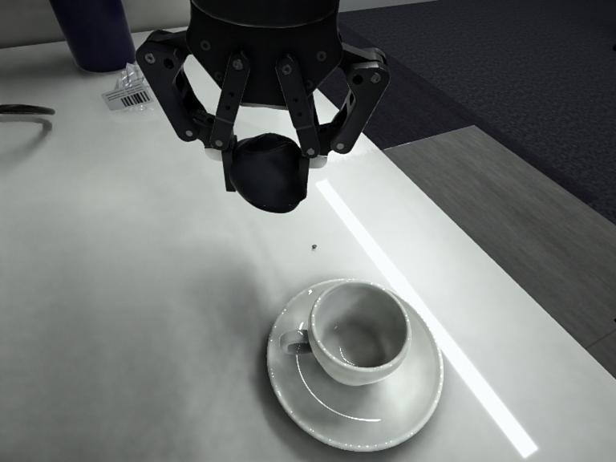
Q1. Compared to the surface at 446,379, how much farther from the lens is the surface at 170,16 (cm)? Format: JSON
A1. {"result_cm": 42.0}

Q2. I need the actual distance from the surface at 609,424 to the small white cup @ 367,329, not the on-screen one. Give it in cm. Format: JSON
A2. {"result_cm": 17.0}

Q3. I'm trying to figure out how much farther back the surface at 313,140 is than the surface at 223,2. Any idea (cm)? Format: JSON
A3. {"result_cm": 7.5}

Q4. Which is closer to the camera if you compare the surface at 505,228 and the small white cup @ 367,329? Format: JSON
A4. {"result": "small white cup @ 367,329"}

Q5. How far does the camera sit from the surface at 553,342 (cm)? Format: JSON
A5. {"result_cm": 28.5}

